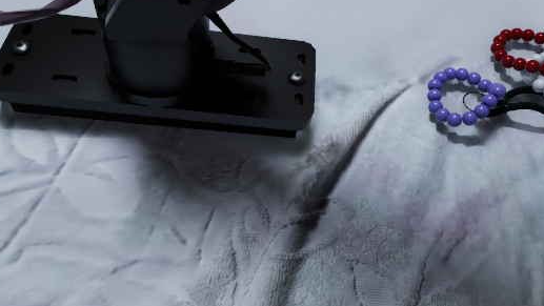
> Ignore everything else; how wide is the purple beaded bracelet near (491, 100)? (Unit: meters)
The purple beaded bracelet near (491, 100): about 0.048 m.
